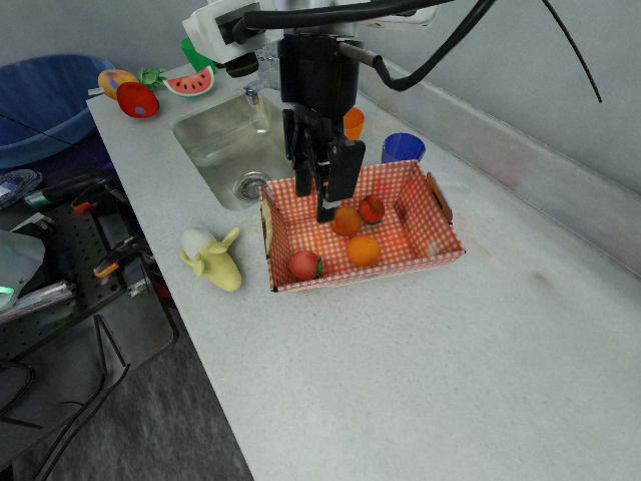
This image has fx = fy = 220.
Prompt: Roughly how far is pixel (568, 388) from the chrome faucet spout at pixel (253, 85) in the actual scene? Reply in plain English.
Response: Straight-line distance, pixel (568, 388) to the chrome faucet spout at pixel (253, 85): 65.6 centimetres.

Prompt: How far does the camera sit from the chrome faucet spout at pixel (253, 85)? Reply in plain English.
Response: The camera is separated from the chrome faucet spout at pixel (253, 85) by 39.3 centimetres.

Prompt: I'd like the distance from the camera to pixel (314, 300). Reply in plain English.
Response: The distance from the camera to pixel (314, 300) comes out to 36.5 centimetres.

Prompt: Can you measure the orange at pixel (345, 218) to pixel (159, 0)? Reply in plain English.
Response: The distance of the orange at pixel (345, 218) from pixel (159, 0) is about 107.9 centimetres.

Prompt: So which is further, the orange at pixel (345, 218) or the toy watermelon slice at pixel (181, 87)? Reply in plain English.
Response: As for the orange at pixel (345, 218) and the toy watermelon slice at pixel (181, 87), the farther away is the toy watermelon slice.

